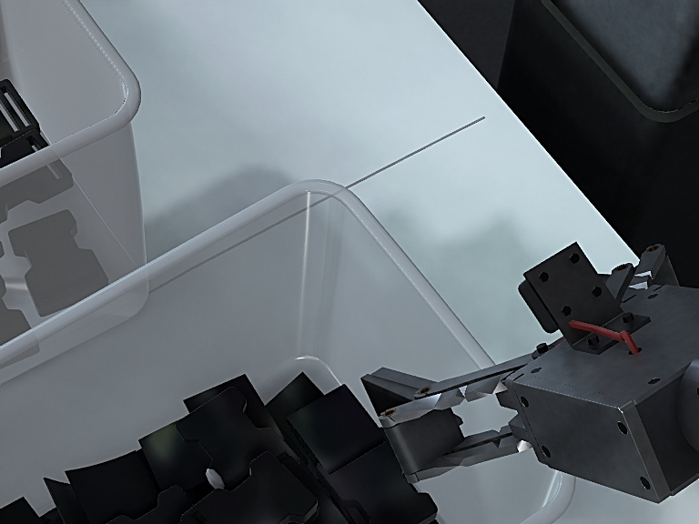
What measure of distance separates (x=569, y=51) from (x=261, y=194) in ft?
0.75

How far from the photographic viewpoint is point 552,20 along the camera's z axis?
3.597 ft

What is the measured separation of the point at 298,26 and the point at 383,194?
0.15m

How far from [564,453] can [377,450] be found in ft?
0.98

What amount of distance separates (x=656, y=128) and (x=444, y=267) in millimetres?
167

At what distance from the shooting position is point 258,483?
866mm

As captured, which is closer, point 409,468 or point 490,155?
point 409,468

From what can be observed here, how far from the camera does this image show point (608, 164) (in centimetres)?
111.9

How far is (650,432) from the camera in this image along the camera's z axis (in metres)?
0.58

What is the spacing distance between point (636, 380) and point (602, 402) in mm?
16

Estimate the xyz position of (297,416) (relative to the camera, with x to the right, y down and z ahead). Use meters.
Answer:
(-0.030, 0.087, 0.935)

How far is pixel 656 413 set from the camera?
0.59m

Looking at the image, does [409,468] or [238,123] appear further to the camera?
[238,123]

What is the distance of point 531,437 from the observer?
25.78 inches

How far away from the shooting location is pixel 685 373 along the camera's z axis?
23.20 inches

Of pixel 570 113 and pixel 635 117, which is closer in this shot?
pixel 635 117

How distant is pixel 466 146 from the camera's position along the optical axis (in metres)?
1.08

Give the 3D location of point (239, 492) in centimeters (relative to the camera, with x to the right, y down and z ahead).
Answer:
(-5.7, 12.1, 86.3)

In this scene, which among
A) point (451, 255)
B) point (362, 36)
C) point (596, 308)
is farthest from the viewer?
point (362, 36)

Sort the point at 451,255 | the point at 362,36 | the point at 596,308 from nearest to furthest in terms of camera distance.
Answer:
the point at 596,308
the point at 451,255
the point at 362,36

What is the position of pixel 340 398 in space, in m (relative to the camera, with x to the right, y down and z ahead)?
(-0.005, 0.078, 0.941)

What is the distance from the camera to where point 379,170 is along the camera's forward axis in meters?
1.06
